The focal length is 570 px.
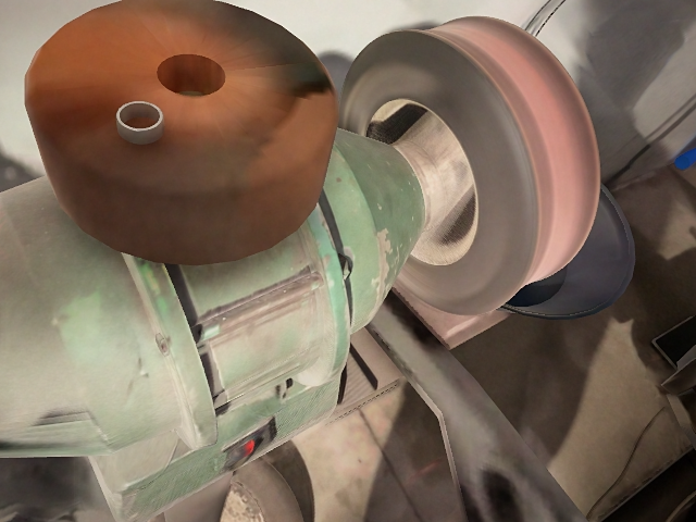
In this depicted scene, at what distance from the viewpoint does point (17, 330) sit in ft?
0.587

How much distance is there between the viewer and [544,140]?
0.835 ft

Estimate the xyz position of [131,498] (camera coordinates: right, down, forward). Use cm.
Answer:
(-10.5, 11.5, 27.6)

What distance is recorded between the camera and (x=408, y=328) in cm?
41.1

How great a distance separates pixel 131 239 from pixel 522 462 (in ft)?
1.002

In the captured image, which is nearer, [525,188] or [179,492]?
[525,188]

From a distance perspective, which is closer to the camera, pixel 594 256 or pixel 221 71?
pixel 221 71

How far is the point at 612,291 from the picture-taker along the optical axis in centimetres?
42.3

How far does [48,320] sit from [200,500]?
0.574 m

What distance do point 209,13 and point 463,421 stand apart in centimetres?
29.4

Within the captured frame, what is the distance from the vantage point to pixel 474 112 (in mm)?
262

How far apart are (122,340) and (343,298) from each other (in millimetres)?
79

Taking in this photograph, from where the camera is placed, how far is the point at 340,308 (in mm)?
218

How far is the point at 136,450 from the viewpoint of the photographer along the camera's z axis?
273 mm

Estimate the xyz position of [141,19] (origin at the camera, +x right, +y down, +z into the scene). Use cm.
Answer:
(-6.6, -7.7, 18.2)

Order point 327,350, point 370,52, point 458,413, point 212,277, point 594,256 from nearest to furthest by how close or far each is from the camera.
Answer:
point 212,277, point 327,350, point 370,52, point 458,413, point 594,256

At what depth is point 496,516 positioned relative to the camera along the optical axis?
1.145ft
